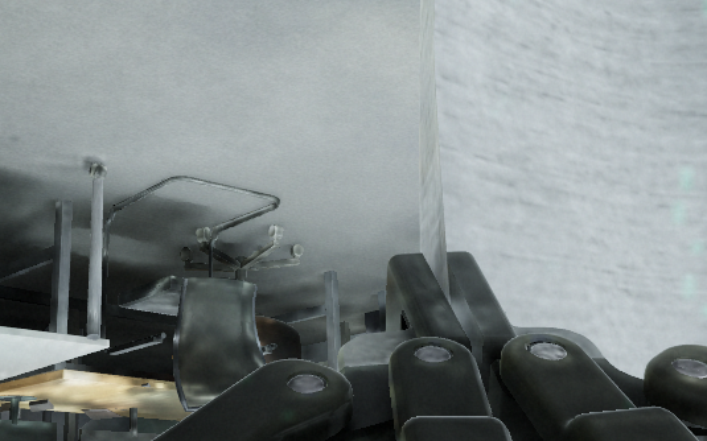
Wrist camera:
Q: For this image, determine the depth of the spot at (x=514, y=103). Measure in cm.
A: 22.2
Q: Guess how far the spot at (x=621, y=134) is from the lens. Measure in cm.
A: 24.5
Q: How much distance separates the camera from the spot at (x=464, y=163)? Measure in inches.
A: 8.1
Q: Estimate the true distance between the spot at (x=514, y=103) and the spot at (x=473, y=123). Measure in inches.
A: 0.6
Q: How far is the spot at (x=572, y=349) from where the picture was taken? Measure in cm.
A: 13.1
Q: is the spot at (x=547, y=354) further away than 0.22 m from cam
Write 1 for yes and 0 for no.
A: 0
